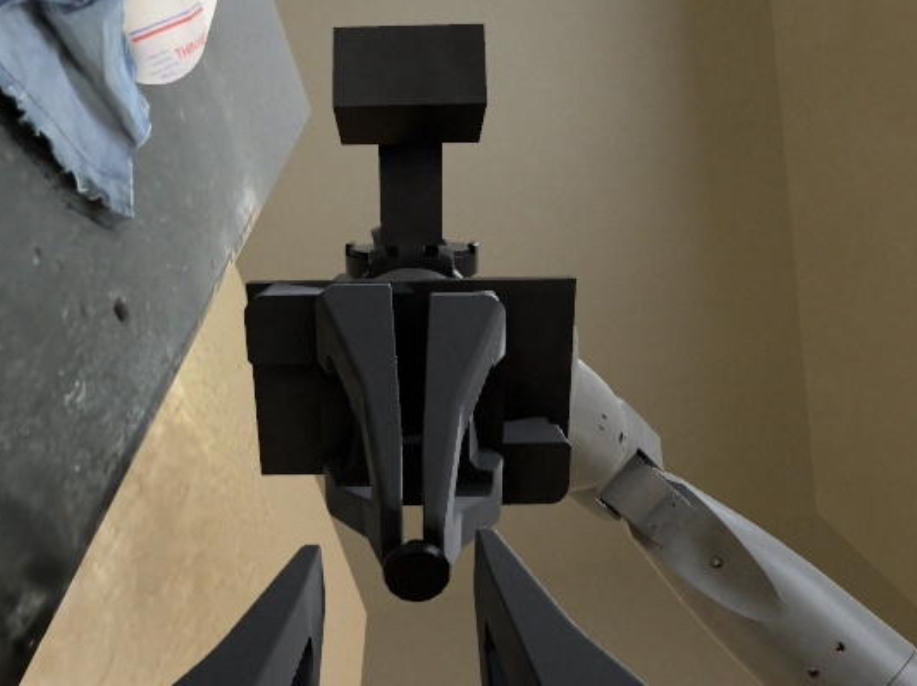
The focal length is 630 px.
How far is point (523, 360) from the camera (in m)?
0.199
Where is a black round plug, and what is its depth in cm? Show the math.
Position in the image: (422, 569)
Endpoints: (387, 589), (444, 555)
Size in pixels = √((444 - 387)² + (589 - 555)²) = 66 px
Real size ≈ 1.1 cm
Depth = focal length × real size / size in pixels = 630 × 1.1 / 66 = 10.5 cm
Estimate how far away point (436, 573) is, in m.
0.104
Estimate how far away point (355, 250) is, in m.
0.303
